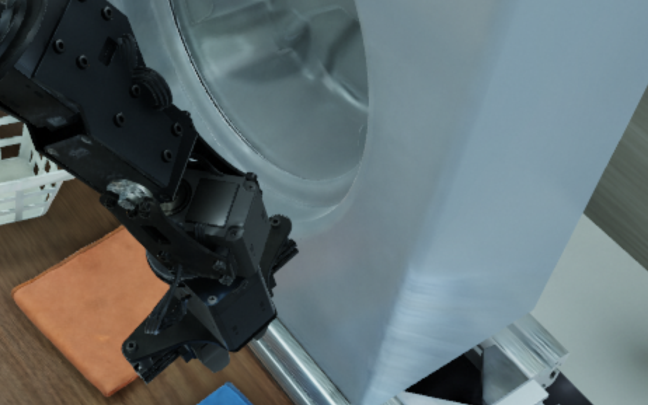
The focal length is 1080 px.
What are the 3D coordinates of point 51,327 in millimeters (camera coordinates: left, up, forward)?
(179, -82, 707)

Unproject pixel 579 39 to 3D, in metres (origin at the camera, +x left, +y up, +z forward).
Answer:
(-0.117, 0.074, 0.497)

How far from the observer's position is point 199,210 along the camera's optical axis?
0.437 m

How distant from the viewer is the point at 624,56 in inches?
21.43

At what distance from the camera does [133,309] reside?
2.393 feet

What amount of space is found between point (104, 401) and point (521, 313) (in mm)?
279

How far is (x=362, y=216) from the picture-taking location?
57.7 centimetres

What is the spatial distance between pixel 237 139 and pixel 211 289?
0.275 m

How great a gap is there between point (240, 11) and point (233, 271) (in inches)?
13.80

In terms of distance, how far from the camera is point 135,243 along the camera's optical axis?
0.766 m

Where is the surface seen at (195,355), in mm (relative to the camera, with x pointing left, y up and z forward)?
(62, -73, 519)

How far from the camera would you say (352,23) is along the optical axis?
28.49 inches

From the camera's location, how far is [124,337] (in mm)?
712

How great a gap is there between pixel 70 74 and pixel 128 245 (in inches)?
15.60

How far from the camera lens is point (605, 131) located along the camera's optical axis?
0.598 metres

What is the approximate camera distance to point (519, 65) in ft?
1.559
